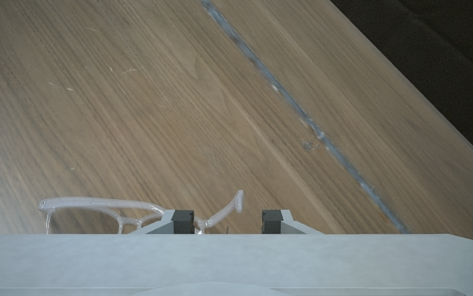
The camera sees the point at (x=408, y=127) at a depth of 554 millimetres.
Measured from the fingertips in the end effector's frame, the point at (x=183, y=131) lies 54 millimetres to the left, 11 millimetres up and 209 millimetres forward.
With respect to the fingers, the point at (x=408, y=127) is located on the right.
